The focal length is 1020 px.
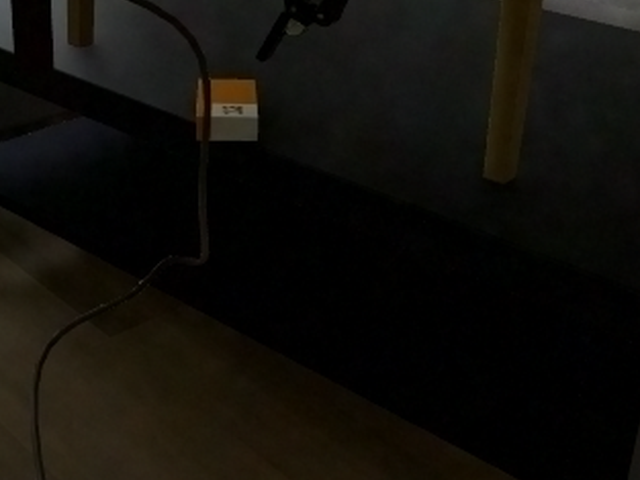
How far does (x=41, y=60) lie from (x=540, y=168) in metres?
0.511

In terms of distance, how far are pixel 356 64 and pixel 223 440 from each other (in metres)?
0.440

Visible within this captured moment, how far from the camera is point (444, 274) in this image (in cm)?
120.0

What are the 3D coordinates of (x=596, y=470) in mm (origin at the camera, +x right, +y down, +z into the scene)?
(221, 184, 841)

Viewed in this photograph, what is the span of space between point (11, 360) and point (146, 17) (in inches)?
17.76

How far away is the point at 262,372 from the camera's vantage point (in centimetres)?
126.8

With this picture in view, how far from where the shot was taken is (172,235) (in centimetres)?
124.9

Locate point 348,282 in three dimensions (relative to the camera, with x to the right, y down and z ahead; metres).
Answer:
(0.033, 0.047, 1.173)

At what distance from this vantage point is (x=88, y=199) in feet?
4.346

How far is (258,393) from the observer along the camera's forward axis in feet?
4.042

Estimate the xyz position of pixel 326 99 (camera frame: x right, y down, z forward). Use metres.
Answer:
(0.006, -0.135, 0.968)

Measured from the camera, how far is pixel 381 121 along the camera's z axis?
3.030 feet

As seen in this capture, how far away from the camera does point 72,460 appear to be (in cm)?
111.6

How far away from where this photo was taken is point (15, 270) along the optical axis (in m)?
1.453

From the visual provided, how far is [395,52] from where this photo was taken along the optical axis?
3.636 feet
